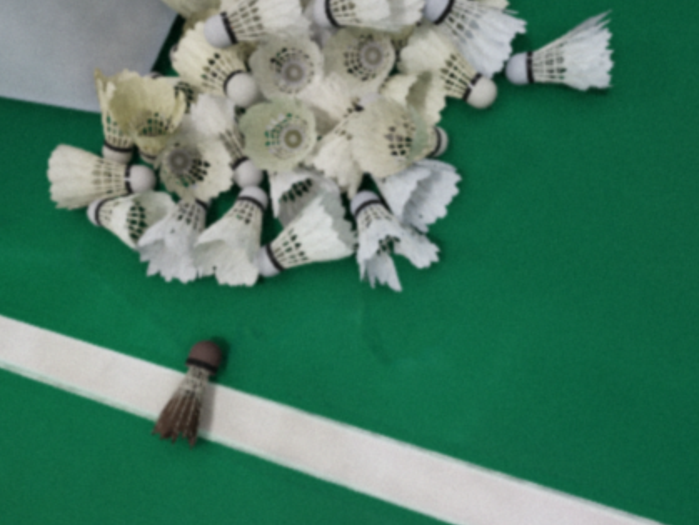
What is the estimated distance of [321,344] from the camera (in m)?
0.484

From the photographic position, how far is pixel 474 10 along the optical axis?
0.495 m

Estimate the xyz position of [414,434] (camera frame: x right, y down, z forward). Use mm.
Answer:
(48, 128, 443)

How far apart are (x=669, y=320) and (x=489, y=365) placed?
13.3 centimetres

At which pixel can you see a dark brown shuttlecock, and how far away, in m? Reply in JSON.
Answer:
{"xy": [207, 365], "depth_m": 0.473}

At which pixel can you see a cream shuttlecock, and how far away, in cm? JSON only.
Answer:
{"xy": [242, 89], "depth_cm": 49.2}

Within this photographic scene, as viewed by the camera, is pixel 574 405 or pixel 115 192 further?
pixel 115 192

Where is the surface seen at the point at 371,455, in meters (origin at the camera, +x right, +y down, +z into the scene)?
(0.016, 0.144, 0.444)

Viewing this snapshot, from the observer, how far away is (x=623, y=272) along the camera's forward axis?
456 millimetres

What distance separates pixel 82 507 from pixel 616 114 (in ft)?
1.775

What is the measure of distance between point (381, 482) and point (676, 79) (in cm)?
40.7

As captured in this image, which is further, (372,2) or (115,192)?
(115,192)

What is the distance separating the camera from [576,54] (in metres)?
0.484

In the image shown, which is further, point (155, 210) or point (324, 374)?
point (155, 210)

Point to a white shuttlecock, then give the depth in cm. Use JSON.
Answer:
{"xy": [586, 62], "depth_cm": 47.9}

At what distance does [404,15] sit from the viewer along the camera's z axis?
0.483 m

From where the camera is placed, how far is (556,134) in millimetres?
510

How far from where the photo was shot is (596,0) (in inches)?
21.70

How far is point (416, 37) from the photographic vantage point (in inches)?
19.97

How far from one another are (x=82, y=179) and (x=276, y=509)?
0.335 meters
